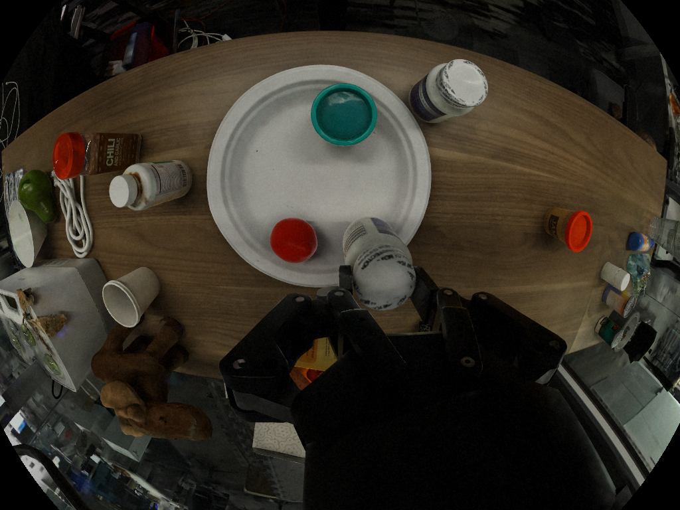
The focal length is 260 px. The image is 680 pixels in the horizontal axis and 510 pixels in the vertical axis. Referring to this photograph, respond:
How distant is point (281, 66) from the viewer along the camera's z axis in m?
0.208

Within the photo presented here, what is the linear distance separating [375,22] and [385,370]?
5.055 ft

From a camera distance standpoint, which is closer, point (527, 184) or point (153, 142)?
point (153, 142)

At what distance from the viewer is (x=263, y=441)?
23.9 cm

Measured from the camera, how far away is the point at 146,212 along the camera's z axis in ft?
0.838

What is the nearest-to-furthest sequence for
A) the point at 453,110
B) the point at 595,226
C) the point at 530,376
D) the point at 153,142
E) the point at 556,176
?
the point at 530,376 < the point at 453,110 < the point at 153,142 < the point at 556,176 < the point at 595,226

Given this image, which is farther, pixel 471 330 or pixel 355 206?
pixel 355 206

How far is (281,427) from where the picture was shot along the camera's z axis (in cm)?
24.7

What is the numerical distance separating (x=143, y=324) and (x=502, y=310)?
1.446ft

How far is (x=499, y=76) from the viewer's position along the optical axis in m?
0.208

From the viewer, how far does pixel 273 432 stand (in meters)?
0.244

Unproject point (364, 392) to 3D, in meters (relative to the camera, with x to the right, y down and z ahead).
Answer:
(0.007, 0.041, 0.070)

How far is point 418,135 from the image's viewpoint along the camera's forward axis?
21.8 cm

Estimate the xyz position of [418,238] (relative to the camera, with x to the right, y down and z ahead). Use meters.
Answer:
(0.085, -0.018, 0.275)

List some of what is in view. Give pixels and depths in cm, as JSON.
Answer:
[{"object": "brown toy animal", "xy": [141, 413], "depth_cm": 16.9}, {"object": "red tomato", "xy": [303, 244], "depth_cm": 22.6}]

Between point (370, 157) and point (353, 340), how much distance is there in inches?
7.91

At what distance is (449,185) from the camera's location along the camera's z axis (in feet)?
0.834

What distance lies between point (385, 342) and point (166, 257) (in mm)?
302
